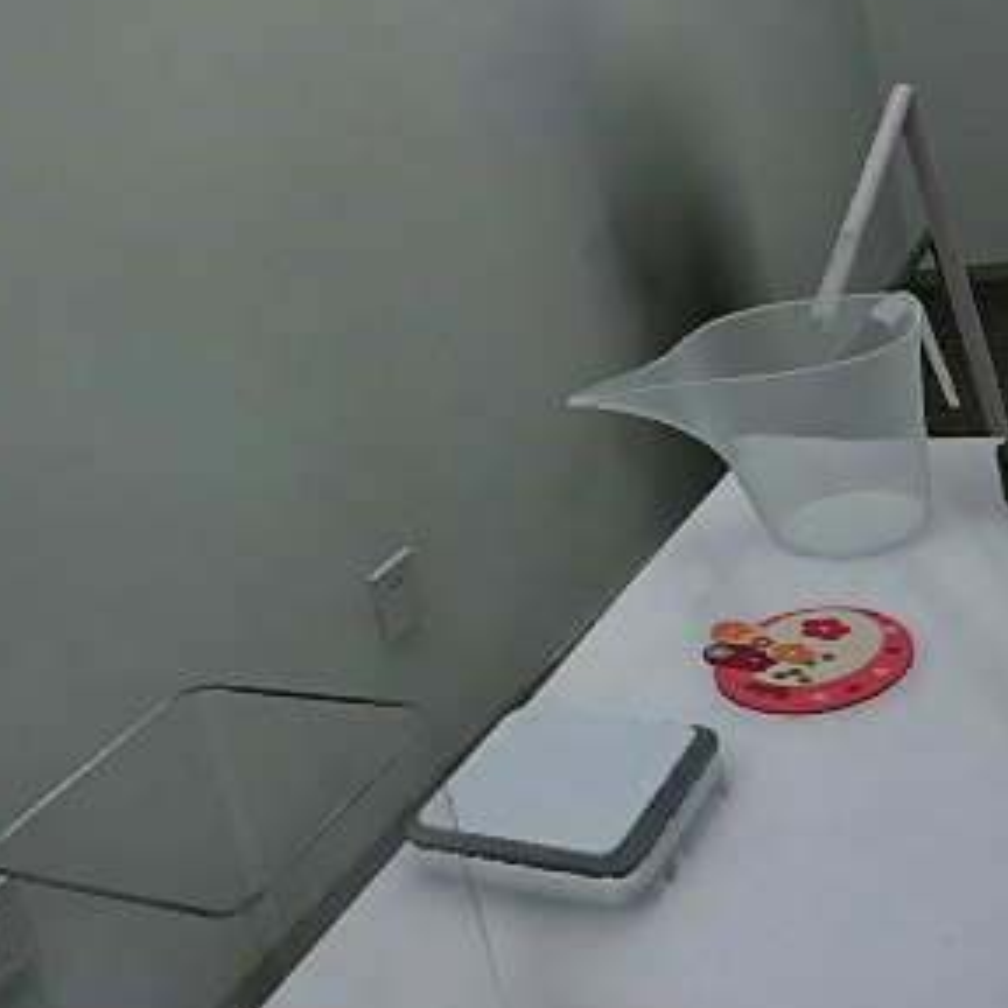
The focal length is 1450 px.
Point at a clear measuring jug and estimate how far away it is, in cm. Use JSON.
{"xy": [841, 383], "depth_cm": 87.1}
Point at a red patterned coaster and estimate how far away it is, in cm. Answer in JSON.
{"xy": [775, 666], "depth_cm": 83.3}
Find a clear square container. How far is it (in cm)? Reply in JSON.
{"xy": [341, 950], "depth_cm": 48.7}
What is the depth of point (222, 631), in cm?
178.8
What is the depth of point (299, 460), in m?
1.929
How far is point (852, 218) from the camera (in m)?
1.808
